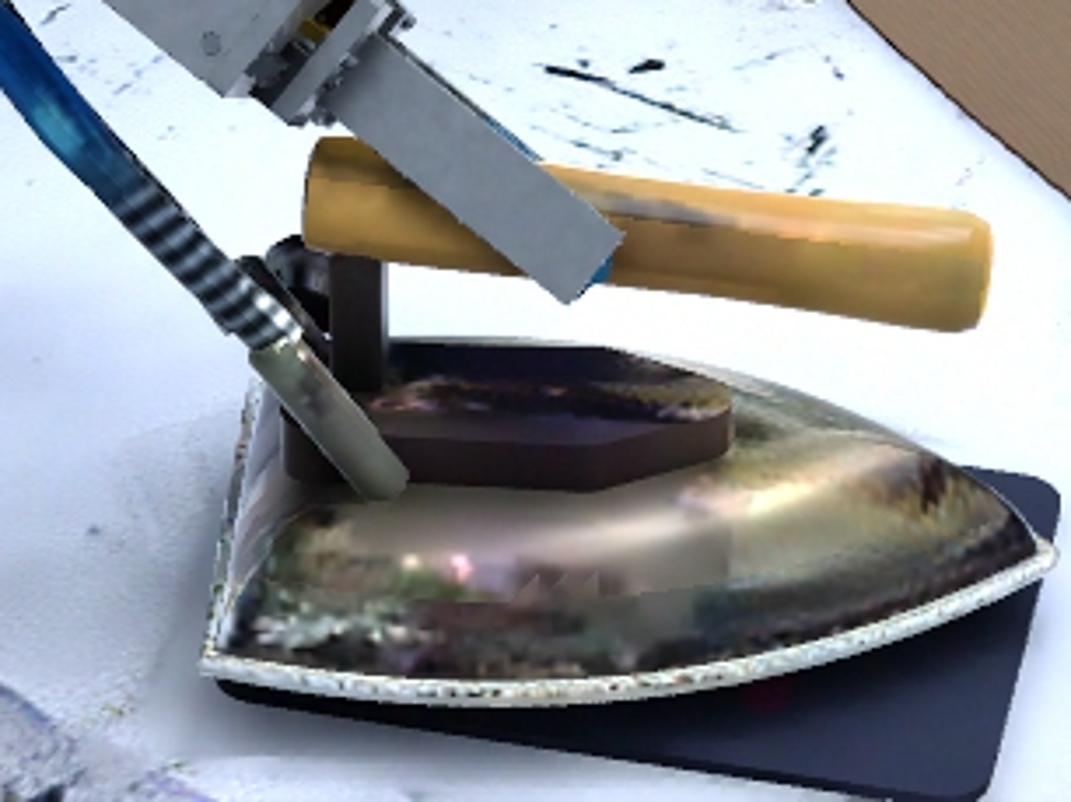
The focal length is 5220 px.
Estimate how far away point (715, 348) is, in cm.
147.2
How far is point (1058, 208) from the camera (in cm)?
153.2
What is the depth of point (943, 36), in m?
1.611
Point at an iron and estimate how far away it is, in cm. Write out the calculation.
Location: (488, 502)
Edges: (245, 408), (965, 471)
Size in pixels = √((965 − 245)² + (471 − 408)²) = 723 px
Physical size ≈ 19.2 cm
Distance = focal length × physical size / size in pixels = 5220 × 19.2 / 723 = 138.6 cm
